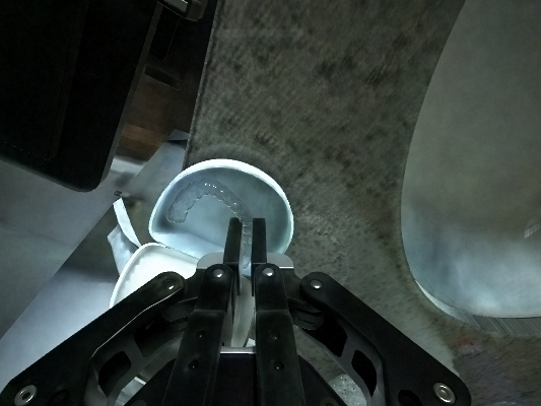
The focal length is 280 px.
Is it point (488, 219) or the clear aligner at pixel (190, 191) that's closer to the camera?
The clear aligner at pixel (190, 191)
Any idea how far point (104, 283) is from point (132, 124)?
About 762 mm
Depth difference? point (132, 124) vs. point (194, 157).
About 851 mm
